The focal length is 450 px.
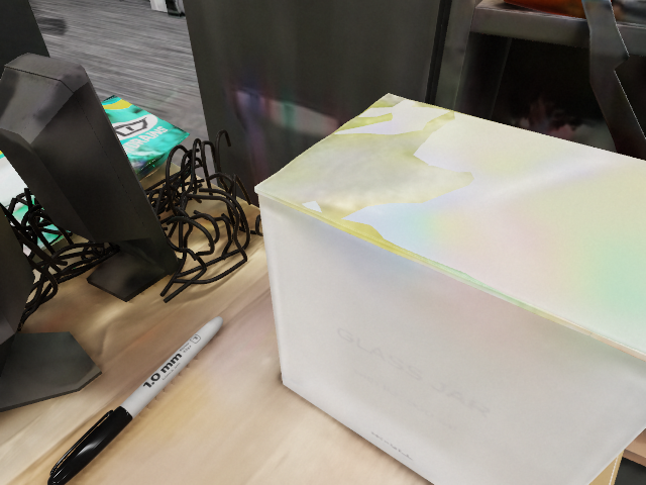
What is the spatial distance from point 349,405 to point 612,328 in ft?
0.502

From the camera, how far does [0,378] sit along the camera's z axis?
289 mm

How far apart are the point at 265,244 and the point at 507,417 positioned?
0.124 metres

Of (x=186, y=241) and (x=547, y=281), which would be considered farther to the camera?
(x=186, y=241)

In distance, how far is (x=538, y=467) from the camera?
0.180 meters

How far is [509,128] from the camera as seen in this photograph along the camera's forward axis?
22.1cm

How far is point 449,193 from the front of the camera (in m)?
0.181

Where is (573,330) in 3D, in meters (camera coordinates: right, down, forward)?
(0.075, 0.026, 0.134)

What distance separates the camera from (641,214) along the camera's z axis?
169 mm

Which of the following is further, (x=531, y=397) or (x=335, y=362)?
(x=335, y=362)

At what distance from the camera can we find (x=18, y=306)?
0.253m

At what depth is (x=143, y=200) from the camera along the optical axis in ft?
1.023

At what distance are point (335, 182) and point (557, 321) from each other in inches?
3.85

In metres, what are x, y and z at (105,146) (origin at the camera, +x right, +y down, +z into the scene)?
(-0.133, -0.059, 0.272)

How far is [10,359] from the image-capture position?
11.80 inches

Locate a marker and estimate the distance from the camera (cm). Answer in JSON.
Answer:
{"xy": [142, 392], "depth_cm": 27.3}

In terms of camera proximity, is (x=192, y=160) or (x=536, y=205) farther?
(x=192, y=160)

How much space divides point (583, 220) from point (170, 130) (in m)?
0.434
